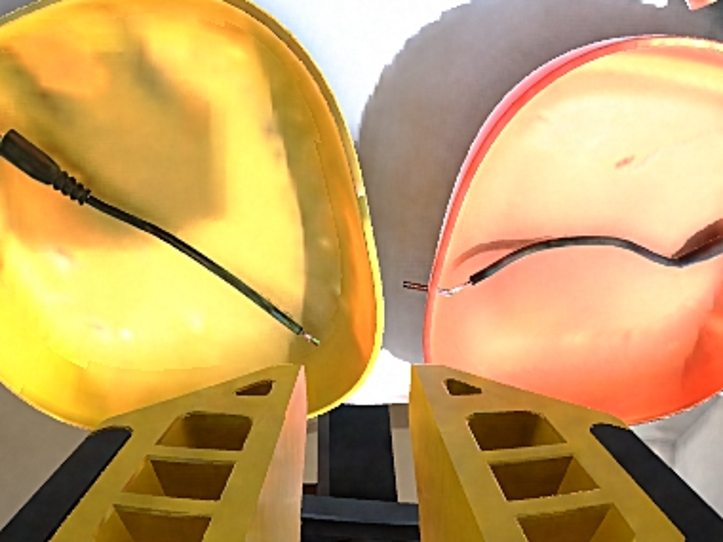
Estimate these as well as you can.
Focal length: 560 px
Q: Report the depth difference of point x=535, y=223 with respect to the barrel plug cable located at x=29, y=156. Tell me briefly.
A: By about 0.030 m.
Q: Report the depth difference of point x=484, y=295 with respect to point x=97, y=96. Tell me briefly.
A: By about 0.047 m.
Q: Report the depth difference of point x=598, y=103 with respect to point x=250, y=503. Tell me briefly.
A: By about 0.088 m.
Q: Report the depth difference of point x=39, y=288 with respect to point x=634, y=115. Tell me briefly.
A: By about 0.031 m.
